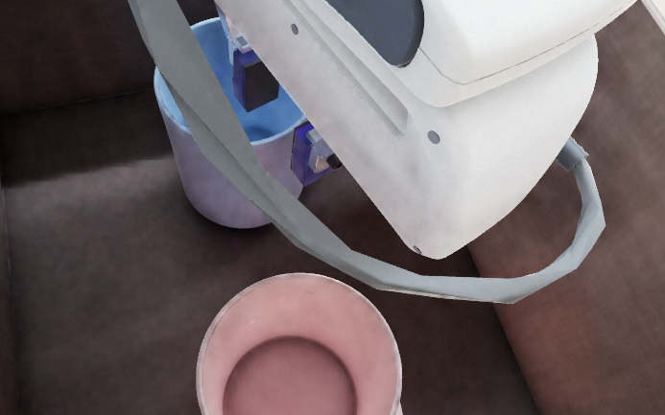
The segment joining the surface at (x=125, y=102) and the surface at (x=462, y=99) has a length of 32.7 cm.
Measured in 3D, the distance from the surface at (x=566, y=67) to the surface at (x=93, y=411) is 28.3 cm.
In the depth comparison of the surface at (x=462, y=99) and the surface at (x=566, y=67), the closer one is the surface at (x=462, y=99).
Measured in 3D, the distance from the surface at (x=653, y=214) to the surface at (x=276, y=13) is 15.4 cm.
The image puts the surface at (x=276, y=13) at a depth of 17.5 cm.
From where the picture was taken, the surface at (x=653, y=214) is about 21.1 cm away.
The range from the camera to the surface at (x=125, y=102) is 38.6 cm.
